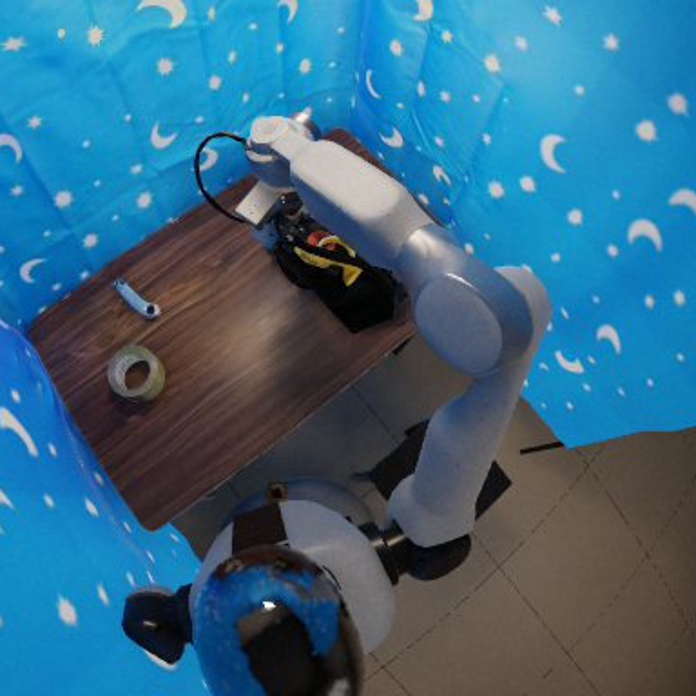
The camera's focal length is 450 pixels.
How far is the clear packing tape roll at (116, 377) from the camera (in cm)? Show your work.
Real size ≈ 12.9 cm
Edge pixels: (114, 353), (155, 395)
Size in the image = √((155 − 114)² + (395 − 353)²) = 59 px
Depth = focal length × real size / size in the image = 450 × 12.9 / 59 = 98.4 cm
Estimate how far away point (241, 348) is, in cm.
100.4
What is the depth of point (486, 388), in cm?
42.7
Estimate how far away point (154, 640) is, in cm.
50.0
